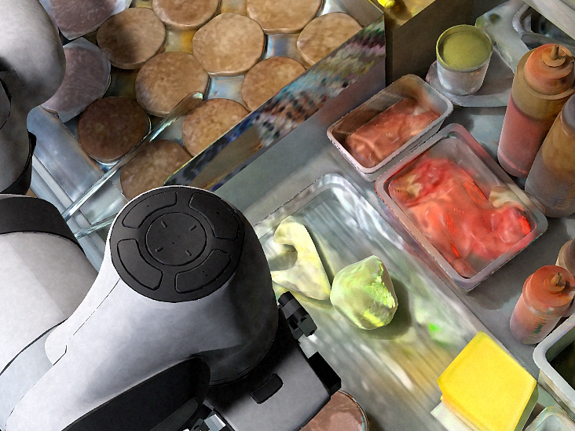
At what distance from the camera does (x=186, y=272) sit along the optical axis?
0.47 metres

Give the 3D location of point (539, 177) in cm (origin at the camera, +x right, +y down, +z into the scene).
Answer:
(33.4, -5.1, 123.1)

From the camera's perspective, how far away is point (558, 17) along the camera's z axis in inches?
36.90

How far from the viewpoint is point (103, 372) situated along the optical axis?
1.568ft

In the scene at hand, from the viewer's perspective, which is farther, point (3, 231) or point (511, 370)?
point (511, 370)

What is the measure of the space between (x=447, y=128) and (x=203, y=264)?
0.88 metres

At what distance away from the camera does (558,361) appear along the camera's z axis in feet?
3.78

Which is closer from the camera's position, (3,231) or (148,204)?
(148,204)

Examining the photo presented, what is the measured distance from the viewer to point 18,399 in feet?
1.60

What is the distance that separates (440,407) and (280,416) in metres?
0.64

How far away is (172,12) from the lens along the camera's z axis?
1310mm

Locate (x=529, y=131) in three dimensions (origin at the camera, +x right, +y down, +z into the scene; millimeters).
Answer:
(315, -109, 1206)

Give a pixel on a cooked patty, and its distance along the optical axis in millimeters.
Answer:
(228,52), 1270 millimeters

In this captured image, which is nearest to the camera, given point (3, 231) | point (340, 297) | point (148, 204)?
point (148, 204)

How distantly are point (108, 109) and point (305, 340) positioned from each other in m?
0.41

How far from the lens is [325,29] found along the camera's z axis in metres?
1.27

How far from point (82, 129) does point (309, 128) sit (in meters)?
0.31

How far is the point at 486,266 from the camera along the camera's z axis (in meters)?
1.23
